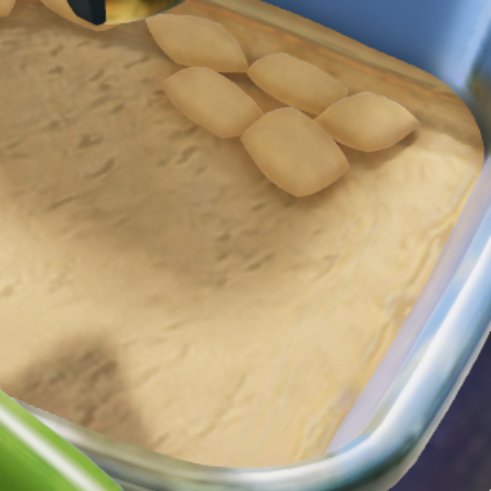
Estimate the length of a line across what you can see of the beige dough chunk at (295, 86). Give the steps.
True span: about 1.7 cm
Endpoints: (287, 104), (307, 63)
Apparent span = sqrt((307 - 287)^2 + (104 - 63)^2) = 46 px
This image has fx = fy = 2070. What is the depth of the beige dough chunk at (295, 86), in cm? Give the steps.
Depth = focal length * true span / apparent span = 2070 * 1.7 / 46 = 76.5 cm
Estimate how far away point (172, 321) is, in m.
0.712
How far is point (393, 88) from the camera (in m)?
0.765
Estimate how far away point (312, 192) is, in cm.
73.6
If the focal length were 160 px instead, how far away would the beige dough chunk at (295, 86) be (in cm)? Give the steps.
Depth = focal length * true span / apparent span = 160 * 1.7 / 46 = 5.9 cm
